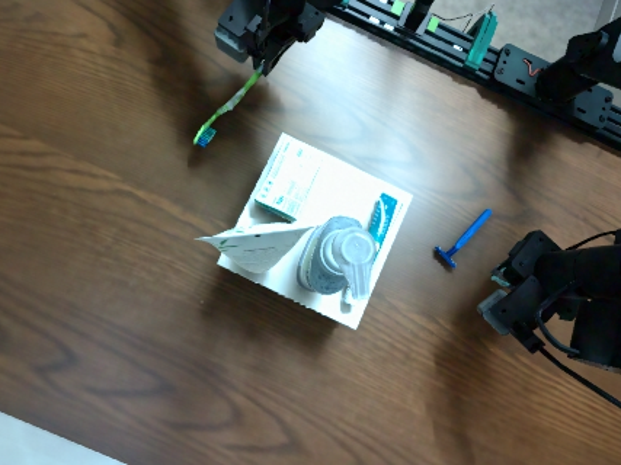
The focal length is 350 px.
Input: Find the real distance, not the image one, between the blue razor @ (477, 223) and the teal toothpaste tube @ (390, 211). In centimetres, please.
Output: 19.7 cm
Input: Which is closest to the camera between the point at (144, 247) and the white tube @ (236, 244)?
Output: the white tube @ (236, 244)
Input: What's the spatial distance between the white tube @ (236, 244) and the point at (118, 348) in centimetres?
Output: 35.2 cm
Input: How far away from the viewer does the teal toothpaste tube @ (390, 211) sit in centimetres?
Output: 44.7 cm
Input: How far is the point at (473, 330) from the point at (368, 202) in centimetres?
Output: 27.6 cm
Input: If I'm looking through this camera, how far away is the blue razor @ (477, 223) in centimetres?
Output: 56.3 cm
